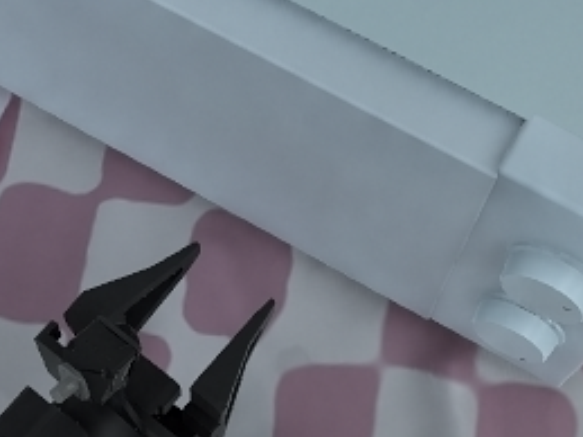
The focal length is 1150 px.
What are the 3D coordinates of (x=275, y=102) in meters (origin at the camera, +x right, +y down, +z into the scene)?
(-0.008, -0.058, 0.592)

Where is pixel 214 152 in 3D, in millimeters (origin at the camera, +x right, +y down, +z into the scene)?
(-46, -39, 697)

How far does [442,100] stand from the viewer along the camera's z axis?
21.63 inches

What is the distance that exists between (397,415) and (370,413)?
0.057 feet

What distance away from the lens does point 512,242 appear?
58.8 cm

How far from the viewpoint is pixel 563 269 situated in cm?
56.8

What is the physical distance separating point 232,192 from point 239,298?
2.86 inches

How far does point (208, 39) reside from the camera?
0.571 metres

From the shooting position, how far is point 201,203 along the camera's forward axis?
0.799 meters

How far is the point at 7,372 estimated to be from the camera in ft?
2.470

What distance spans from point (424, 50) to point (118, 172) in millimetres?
315

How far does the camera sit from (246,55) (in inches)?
22.18

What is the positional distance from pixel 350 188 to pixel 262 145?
0.056 m

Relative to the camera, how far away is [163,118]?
69.5cm

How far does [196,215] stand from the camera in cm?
79.5

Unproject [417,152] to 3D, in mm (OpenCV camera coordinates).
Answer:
(59, -31, 555)
